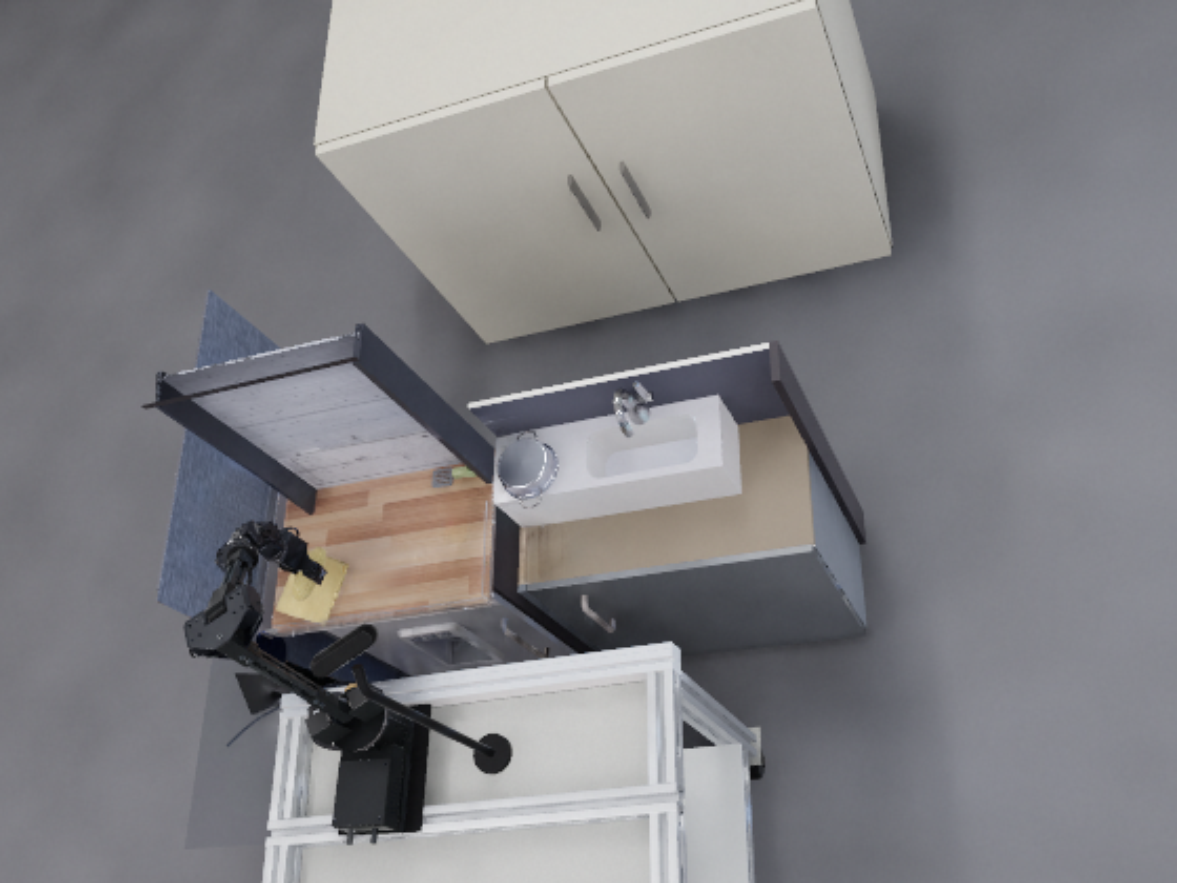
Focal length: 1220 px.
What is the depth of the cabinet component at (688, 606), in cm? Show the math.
Real size: about 47.2 cm
Opposite edges: (565, 621), (840, 589)
Size in pixels = sqrt((840 - 565)^2 + (621 - 589)^2) = 277 px
Depth = focal length * real size / size in pixels = 1220 * 47.2 / 277 = 207.9 cm
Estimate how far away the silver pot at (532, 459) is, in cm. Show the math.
Real size: about 9.6 cm
Opposite edges: (506, 491), (550, 448)
Size in pixels = sqrt((550 - 506)^2 + (491 - 448)^2) = 62 px
Depth = focal length * real size / size in pixels = 1220 * 9.6 / 62 = 188.9 cm
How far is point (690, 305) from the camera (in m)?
2.614
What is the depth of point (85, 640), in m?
2.905
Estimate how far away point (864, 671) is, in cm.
216.0
